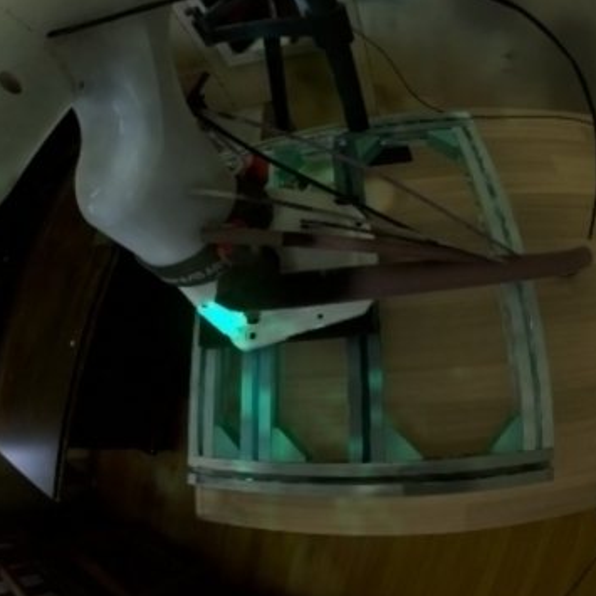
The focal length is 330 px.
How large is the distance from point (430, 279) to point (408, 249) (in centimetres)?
3.4

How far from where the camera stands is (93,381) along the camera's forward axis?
0.81 meters

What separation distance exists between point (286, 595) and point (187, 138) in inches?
52.63

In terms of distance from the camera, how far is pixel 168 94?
0.546ft

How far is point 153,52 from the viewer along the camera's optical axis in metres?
0.14

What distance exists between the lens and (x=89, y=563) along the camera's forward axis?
2.176ft

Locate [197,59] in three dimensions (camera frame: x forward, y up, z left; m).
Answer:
(1.061, 0.970, 0.382)

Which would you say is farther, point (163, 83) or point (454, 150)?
point (454, 150)

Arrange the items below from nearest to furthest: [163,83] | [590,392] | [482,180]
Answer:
[163,83] → [590,392] → [482,180]

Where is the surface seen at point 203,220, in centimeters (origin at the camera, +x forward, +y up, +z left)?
(23.4, 5.8, 6.8)

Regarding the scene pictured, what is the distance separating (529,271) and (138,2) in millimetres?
389

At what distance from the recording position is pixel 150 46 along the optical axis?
5.42 inches

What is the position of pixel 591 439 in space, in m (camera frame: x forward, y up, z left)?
(0.253, -0.145, -0.344)

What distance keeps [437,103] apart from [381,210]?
99.7cm

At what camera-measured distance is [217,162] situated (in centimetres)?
23.4

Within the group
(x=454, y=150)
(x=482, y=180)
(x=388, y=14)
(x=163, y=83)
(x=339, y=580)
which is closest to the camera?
(x=163, y=83)

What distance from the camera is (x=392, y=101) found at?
1129 millimetres

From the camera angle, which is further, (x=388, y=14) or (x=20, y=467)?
(x=388, y=14)

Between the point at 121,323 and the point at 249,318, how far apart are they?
769mm

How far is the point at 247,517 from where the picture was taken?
340 millimetres

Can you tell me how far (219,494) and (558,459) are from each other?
41.6 centimetres

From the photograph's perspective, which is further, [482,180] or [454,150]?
[454,150]

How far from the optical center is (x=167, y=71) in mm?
159
